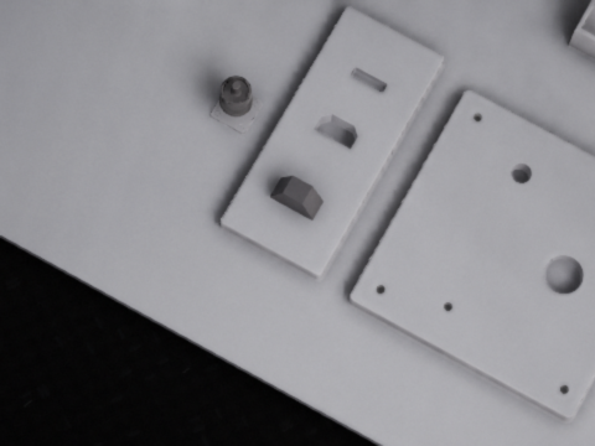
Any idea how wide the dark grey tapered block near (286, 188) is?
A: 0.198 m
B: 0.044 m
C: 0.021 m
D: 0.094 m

C: 0.021 m

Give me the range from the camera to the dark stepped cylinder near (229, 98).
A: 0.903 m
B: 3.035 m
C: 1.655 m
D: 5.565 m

A: 0.903 m

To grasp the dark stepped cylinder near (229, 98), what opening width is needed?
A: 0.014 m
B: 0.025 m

A: 0.014 m

